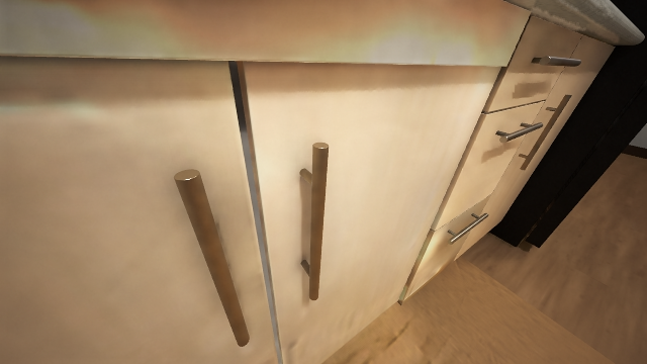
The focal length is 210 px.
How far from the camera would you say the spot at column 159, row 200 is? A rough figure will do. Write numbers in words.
Five inches.
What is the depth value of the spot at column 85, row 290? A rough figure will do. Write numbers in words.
Five inches.
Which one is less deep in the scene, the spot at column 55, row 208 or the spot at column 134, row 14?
The spot at column 134, row 14.
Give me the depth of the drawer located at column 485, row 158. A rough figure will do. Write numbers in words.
Eighteen inches.
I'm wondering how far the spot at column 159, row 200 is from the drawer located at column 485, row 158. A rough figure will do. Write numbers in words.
Twenty-two inches.
